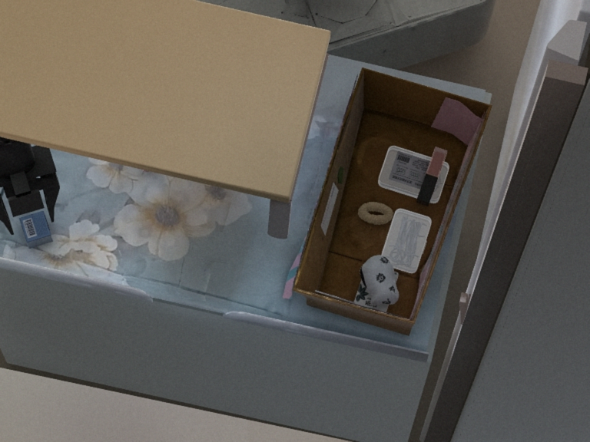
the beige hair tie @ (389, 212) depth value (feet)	10.8
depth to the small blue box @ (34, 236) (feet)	10.7
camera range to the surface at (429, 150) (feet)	10.9
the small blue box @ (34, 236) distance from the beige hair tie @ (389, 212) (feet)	1.6
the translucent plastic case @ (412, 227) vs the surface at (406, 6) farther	surface at (406, 6)
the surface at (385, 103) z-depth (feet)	10.9
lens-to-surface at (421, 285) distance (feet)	10.5
